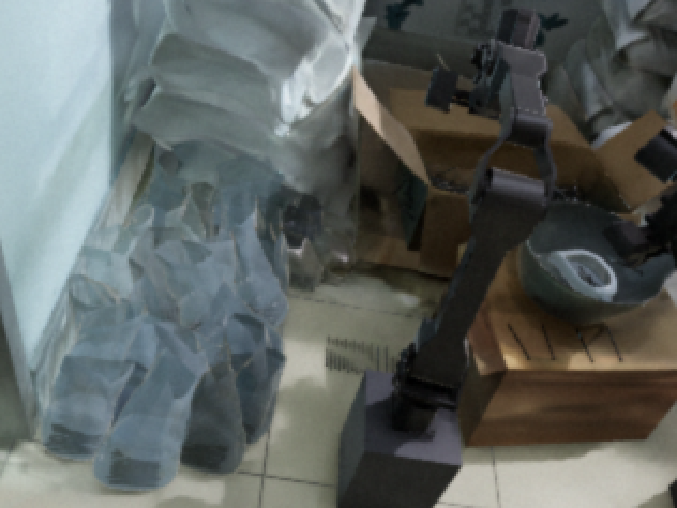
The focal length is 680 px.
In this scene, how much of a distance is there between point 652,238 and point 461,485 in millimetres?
504

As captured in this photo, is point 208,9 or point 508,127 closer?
point 508,127

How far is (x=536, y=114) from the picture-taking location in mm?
783

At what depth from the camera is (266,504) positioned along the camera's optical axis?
3.450ft

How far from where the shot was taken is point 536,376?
1.112m

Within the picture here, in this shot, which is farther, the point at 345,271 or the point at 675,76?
the point at 675,76

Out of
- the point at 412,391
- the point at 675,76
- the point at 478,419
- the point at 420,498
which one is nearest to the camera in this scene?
the point at 412,391

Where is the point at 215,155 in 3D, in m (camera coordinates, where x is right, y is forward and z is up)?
(-0.244, 1.332, 0.194)

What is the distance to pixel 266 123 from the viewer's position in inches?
49.99

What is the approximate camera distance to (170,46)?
1227 millimetres

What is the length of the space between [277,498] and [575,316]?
22.41 inches

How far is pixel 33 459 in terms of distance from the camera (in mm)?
1021

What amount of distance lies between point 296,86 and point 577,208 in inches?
21.95

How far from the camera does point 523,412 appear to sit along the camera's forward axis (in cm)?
117.1

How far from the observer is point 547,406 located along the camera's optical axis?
1.171 meters

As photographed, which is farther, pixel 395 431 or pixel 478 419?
pixel 478 419

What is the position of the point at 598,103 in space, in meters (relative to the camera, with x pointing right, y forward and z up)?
(0.615, 1.660, 0.355)

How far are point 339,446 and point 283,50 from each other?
69.6 cm

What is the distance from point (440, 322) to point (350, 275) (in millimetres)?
590

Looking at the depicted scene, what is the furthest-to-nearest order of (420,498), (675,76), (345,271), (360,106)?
1. (675,76)
2. (345,271)
3. (360,106)
4. (420,498)

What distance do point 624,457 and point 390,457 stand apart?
1.839 feet

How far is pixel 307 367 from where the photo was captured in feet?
4.124

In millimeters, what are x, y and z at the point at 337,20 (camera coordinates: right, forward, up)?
(-3, 1145, 389)
